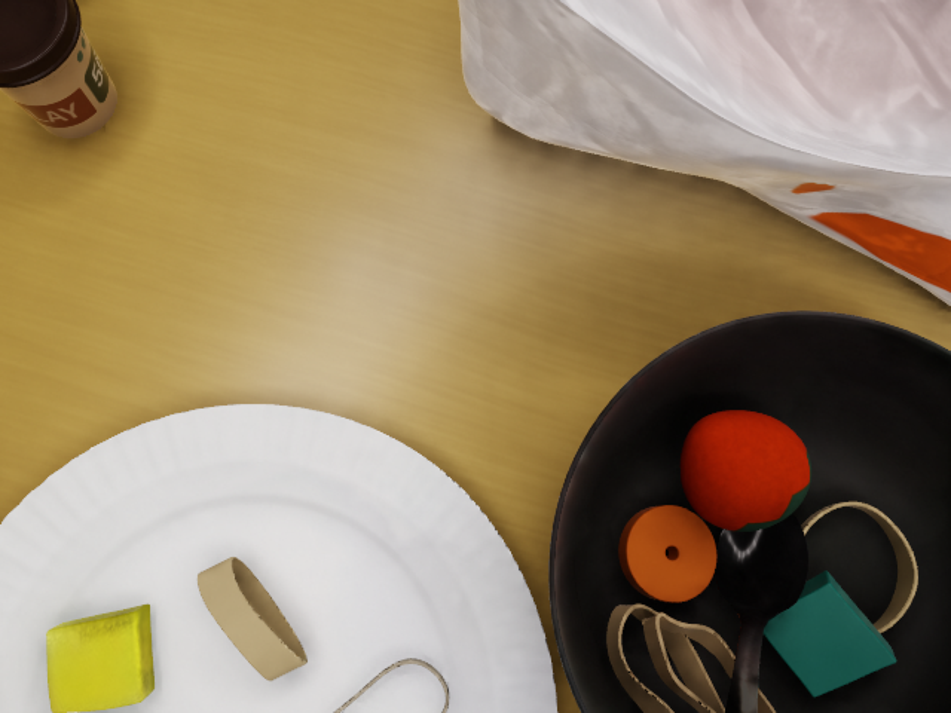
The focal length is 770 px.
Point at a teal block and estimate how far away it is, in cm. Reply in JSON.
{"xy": [837, 658], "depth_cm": 26.2}
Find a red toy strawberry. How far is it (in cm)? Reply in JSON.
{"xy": [757, 470], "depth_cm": 25.5}
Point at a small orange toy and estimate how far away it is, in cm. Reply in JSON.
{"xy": [687, 528], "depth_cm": 28.5}
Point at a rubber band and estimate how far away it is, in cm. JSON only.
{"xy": [711, 635], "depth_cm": 27.5}
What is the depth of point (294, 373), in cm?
31.7
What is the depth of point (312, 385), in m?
0.32
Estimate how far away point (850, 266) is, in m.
0.33
